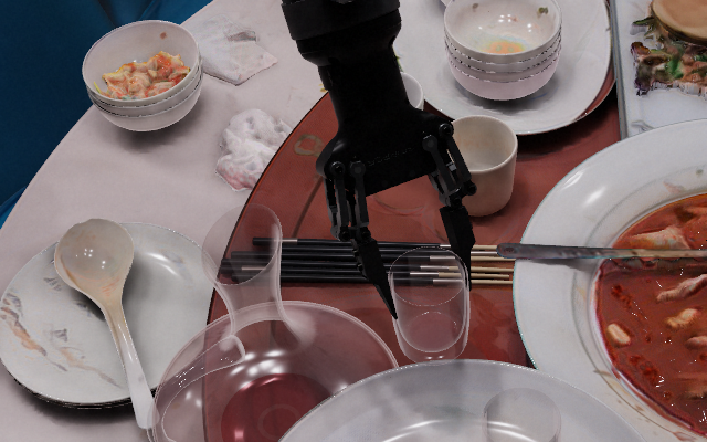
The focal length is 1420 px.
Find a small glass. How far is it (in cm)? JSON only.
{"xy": [415, 296], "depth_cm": 100.7}
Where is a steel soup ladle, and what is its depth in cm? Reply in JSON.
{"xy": [508, 250], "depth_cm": 115.3}
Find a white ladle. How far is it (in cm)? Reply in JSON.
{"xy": [108, 246], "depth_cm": 134.5}
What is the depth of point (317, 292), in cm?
125.9
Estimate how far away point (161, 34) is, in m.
1.496
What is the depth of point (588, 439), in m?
1.019
